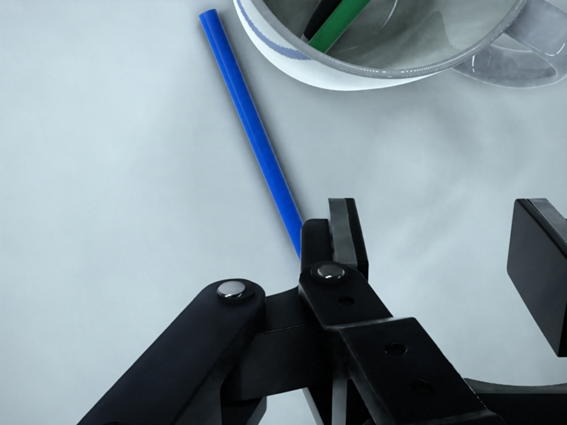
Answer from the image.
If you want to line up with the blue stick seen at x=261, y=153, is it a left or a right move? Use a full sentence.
From the hand's current position, the blue stick seen at x=261, y=153 is to the left.
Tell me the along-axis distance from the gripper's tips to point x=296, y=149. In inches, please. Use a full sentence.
In the gripper's forward direction, the gap from the tips to point x=296, y=149 measures 4.5 in.
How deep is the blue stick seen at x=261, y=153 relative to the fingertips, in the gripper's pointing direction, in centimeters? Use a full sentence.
The forward offset of the blue stick seen at x=261, y=153 from the gripper's fingertips along the tool axis is 10.5 cm.
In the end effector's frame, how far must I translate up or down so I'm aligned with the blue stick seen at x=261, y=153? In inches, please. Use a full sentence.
The TCP, moving up or down in the gripper's frame to center on the blue stick seen at x=261, y=153, needs to go 0.5 in down.
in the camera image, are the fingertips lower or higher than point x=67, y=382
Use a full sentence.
In the camera image, the fingertips appear higher than point x=67, y=382.
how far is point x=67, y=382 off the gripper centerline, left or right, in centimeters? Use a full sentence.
The lateral shift required before the jaws line up with point x=67, y=382 is 13.1 cm left.
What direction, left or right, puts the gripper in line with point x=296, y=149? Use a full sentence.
To line up with point x=296, y=149, the gripper must shift left.
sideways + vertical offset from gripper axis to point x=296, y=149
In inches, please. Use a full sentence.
In the end effector's frame, pointing the fingers straight at point x=296, y=149 calls for a shift of 1.3 in left and 0.6 in down.
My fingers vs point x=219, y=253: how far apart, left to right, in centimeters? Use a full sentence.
The left-right offset of point x=219, y=253 with respect to the end effector is 6.7 cm left.
